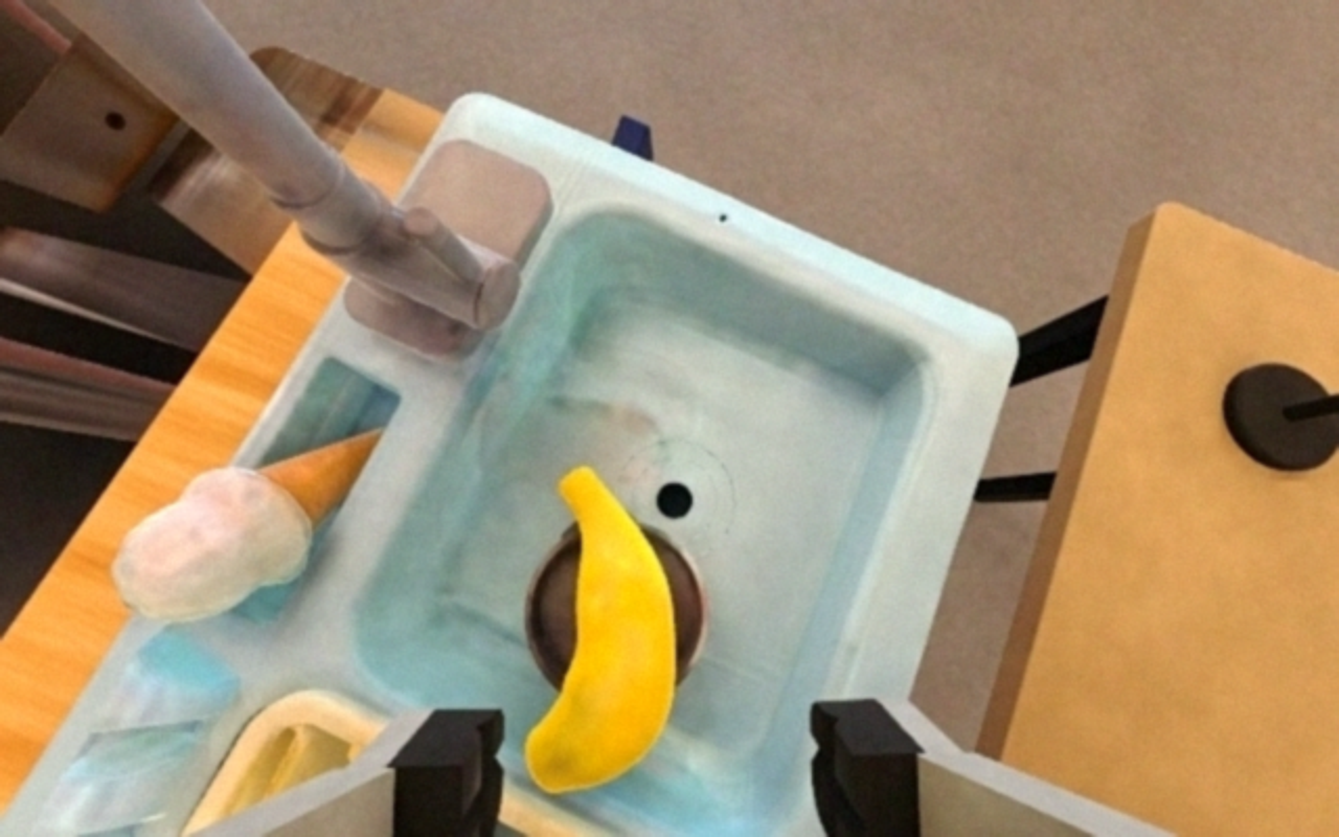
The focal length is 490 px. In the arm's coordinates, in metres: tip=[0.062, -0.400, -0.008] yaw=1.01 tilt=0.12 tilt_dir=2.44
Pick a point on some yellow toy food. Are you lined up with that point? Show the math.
Yellow toy food: at (607, 685)
Spot straight below the gripper: (651, 637)
Gap right in the image ≈ -0.014 m
Gap up in the image ≈ -0.012 m
Image right, in the arm's axes = (cos(yaw), sin(yaw)) = (cos(1.01), sin(1.01)) = (0.532, 0.847)
Image up, in the arm's axes = (-sin(yaw), cos(yaw)) = (-0.847, 0.532)
Move = gap right · image right + gap up · image up = -0.014 · (0.532, 0.847) + (-0.012) · (-0.847, 0.532) = (0.003, -0.018) m
New position = tip + move = (0.062, -0.400) + (0.003, -0.018) = (0.065, -0.418) m
Distance to move = √(0.003² + (-0.018)²) = 0.018 m
Lined up (within 0.02 m)? 0.018 < 0.02, so yes
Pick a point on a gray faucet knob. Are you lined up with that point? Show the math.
Gray faucet knob: at (498, 293)
Spot straight below the gripper: (651, 637)
Gap right in the image ≈ -0.049 m
Gap up in the image ≈ 0.106 m
Image right, in the arm's axes = (cos(yaw), sin(yaw)) = (cos(1.01), sin(1.01)) = (0.532, 0.847)
Image up, in the arm's axes = (-sin(yaw), cos(yaw)) = (-0.847, 0.532)
Move = gap right · image right + gap up · image up = -0.049 · (0.532, 0.847) + 0.106 · (-0.847, 0.532) = (-0.116, 0.015) m
New position = tip + move = (0.062, -0.400) + (-0.116, 0.015) = (-0.054, -0.385) m
Distance to move = √((-0.116)² + 0.015²) = 0.117 m
Lined up (within 0.02 m)? 0.117 ≥ 0.02, so no
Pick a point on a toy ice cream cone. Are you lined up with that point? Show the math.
Toy ice cream cone: at (187, 557)
Spot straight below the gripper: (651, 637)
Gap right in the image ≈ -0.132 m
Gap up in the image ≈ 0.026 m
Image right, in the arm's axes = (cos(yaw), sin(yaw)) = (cos(1.01), sin(1.01)) = (0.532, 0.847)
Image up, in the arm's axes = (-sin(yaw), cos(yaw)) = (-0.847, 0.532)
Move = gap right · image right + gap up · image up = -0.132 · (0.532, 0.847) + 0.026 · (-0.847, 0.532) = (-0.092, -0.098) m
New position = tip + move = (0.062, -0.400) + (-0.092, -0.098) = (-0.030, -0.498) m
Distance to move = √((-0.092)² + (-0.098)²) = 0.134 m
Lined up (within 0.02 m)? 0.134 ≥ 0.02, so no
